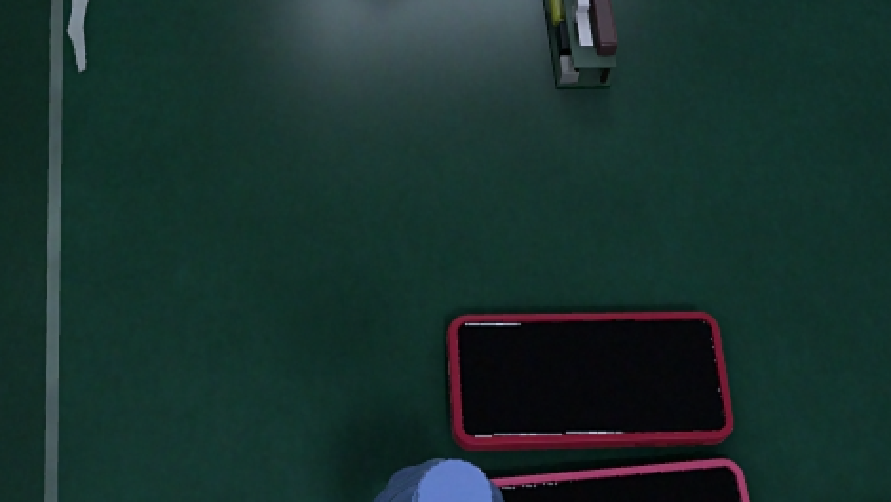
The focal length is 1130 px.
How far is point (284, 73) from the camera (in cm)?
76.2
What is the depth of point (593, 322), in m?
0.693
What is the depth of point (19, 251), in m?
0.694
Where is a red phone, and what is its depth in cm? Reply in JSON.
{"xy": [605, 388], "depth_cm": 67.6}
